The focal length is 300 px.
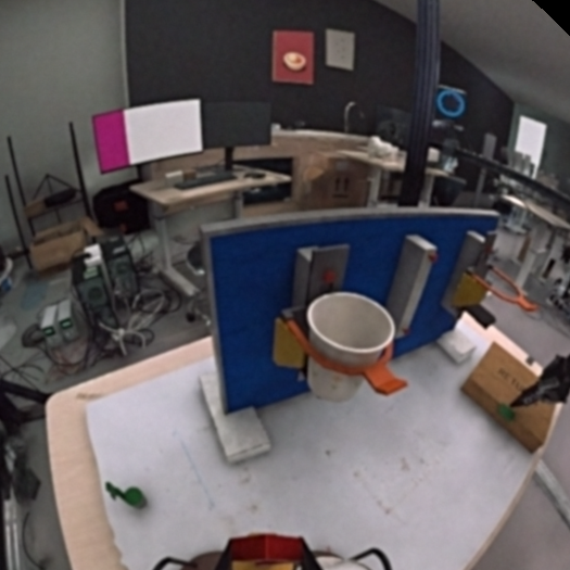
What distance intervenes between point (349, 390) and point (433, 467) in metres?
0.249

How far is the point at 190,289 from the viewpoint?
163.0 centimetres

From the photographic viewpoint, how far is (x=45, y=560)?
0.422 meters

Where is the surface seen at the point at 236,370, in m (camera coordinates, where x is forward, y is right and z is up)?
(0.333, -0.056, -0.099)

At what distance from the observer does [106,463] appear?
30.3 cm

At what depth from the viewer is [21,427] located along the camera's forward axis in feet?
2.736

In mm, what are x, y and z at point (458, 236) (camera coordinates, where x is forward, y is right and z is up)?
(396, 260, 81)

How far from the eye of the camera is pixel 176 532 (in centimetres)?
24.3

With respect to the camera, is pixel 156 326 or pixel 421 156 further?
pixel 156 326

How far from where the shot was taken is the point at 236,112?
5.401 feet

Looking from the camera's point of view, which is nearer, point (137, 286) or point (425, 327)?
point (425, 327)

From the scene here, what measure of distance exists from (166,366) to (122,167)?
137.0cm

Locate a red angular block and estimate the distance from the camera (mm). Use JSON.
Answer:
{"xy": [271, 554], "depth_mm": 70}

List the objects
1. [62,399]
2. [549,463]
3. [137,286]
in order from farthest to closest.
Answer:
[137,286]
[549,463]
[62,399]

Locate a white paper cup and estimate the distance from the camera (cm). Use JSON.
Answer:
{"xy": [356, 317], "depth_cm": 27.3}

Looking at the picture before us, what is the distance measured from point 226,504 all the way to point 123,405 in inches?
8.98

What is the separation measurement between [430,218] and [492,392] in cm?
32.3

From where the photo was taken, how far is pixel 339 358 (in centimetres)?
21.9

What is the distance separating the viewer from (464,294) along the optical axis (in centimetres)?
39.2
